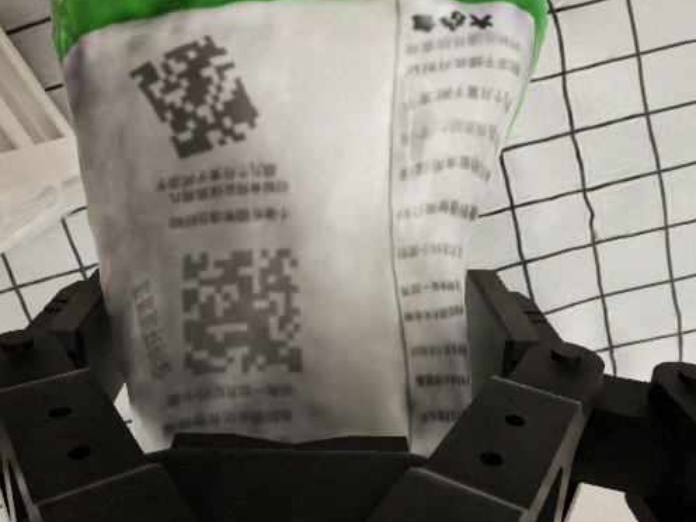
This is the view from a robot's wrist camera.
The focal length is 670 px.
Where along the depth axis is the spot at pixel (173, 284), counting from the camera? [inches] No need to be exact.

It's roughly 4 in from the lens.

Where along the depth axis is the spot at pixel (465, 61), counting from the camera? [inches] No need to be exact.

It's roughly 4 in from the lens.

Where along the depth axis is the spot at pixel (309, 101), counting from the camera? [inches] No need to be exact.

It's roughly 4 in from the lens.

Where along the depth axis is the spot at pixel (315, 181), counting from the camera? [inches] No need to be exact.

It's roughly 4 in from the lens.

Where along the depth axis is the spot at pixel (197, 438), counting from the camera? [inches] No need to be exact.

It's roughly 4 in from the lens.

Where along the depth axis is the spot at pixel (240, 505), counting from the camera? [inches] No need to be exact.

It's roughly 3 in from the lens.

